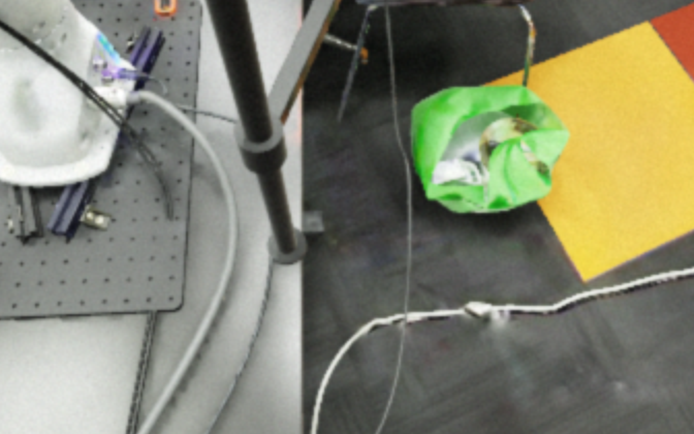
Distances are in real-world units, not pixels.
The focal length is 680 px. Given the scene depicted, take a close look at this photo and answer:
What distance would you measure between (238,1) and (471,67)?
161.7 cm

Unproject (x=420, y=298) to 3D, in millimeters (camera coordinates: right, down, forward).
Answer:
(184, 200, 1690)

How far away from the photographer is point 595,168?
1810mm

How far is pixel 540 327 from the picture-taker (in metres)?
1.661

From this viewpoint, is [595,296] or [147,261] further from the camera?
[595,296]

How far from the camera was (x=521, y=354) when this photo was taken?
64.54 inches

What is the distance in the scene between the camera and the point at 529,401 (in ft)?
5.252

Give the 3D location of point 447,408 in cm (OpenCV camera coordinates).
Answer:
(23.6, 44.1, 159.9)

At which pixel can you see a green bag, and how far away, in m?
[507, 156], 1.559 m

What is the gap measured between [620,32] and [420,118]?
81.3cm

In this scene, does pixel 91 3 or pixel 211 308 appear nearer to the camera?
pixel 211 308

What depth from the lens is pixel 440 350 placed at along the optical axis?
164.5 cm

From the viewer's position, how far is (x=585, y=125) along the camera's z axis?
1857 mm

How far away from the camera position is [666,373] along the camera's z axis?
1619 millimetres

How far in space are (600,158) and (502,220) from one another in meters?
0.337

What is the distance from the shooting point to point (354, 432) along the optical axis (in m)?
1.583

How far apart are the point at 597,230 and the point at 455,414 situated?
1.976 feet

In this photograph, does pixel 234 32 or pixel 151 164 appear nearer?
pixel 234 32
